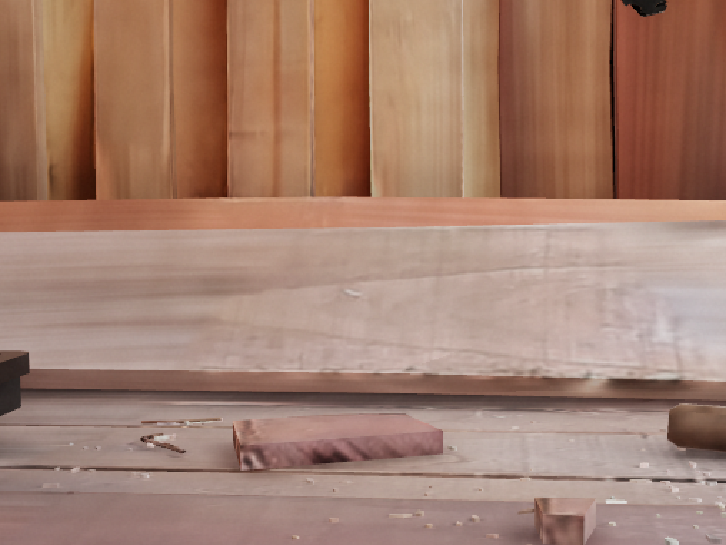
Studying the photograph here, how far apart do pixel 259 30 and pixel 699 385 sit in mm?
371

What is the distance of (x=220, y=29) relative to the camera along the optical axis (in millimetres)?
852

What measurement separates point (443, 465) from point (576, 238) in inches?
9.03

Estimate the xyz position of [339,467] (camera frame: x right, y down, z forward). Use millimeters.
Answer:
(-10, 86, 551)

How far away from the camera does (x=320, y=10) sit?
842 mm

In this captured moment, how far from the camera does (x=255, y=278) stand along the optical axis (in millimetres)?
744

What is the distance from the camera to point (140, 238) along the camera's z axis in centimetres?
78.5

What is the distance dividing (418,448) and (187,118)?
0.37 m

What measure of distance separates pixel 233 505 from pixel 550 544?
123 millimetres

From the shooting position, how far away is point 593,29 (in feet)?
2.66

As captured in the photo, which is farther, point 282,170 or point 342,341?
point 282,170

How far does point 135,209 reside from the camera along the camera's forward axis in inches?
32.99

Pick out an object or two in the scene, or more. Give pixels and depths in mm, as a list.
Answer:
- small reddish wood block (572,514): 408 mm
- reddish wood offcut (315,431): 572 mm

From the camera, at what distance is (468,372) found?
0.67 meters

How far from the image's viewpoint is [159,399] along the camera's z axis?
72.6 centimetres

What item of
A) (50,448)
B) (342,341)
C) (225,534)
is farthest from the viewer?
(342,341)

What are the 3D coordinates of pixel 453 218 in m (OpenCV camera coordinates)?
(0.058, -0.035, 0.802)

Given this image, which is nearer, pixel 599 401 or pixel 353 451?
pixel 353 451
